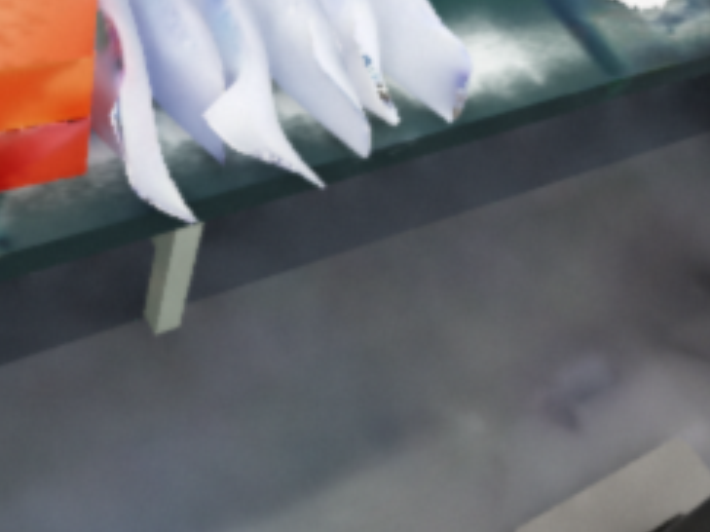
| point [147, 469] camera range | 1.49 metres |
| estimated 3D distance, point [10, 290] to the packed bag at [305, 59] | 0.91 metres |
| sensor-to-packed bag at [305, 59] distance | 0.85 metres |
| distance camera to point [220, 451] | 1.53 metres |
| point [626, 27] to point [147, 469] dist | 0.90 metres |
